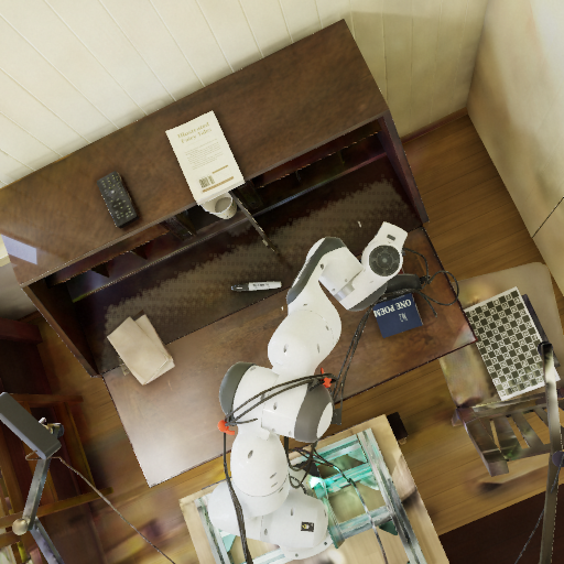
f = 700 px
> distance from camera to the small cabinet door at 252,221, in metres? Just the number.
1.70
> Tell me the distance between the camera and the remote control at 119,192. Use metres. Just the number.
1.71
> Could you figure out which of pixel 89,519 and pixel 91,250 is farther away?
pixel 89,519
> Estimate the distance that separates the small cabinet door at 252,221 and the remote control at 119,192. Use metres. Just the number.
0.33
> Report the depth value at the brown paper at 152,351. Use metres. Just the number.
1.92
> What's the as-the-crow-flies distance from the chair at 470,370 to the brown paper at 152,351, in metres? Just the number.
0.94
